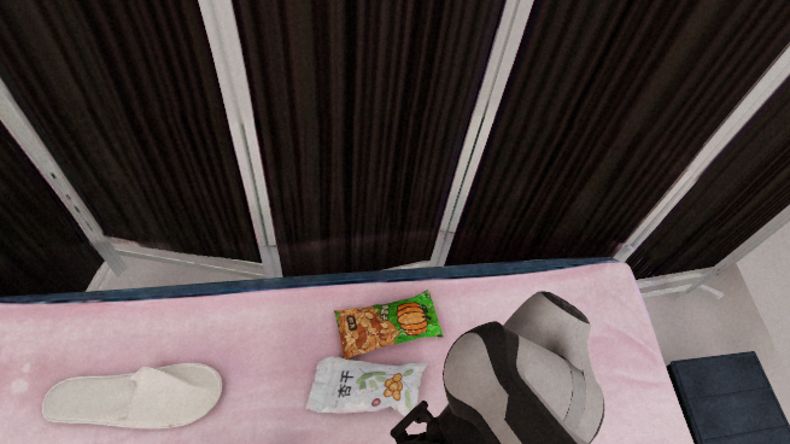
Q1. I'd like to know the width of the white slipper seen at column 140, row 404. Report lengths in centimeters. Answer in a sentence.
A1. The white slipper seen at column 140, row 404 is approximately 9.6 cm in width.

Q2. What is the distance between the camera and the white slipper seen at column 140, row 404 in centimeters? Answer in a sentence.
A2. Measured from the camera, the white slipper seen at column 140, row 404 is 91.9 cm away.

